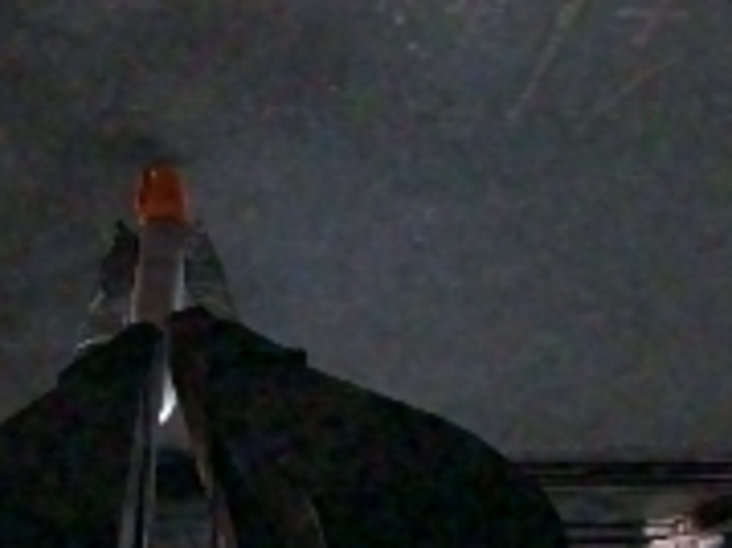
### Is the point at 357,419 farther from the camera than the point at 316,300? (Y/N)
N.

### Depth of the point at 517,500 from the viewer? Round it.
8cm.

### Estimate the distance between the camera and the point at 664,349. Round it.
49cm.

